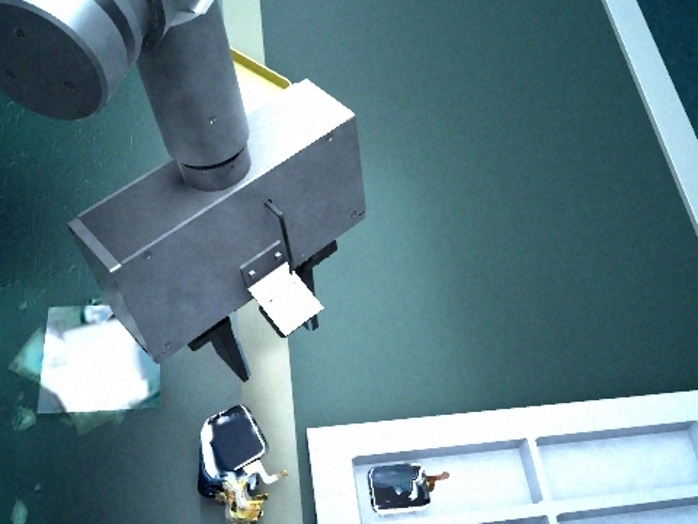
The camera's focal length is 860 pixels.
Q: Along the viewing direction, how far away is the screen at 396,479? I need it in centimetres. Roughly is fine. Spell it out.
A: Sixty-seven centimetres
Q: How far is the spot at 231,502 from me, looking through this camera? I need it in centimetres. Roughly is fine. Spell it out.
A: Sixty-four centimetres
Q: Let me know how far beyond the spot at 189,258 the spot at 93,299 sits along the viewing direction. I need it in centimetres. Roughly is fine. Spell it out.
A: Thirty centimetres
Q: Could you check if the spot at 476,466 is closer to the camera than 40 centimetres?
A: No
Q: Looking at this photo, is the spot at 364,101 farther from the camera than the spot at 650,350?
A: Yes
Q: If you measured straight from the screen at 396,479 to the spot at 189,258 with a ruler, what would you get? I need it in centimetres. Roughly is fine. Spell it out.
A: Thirty-one centimetres
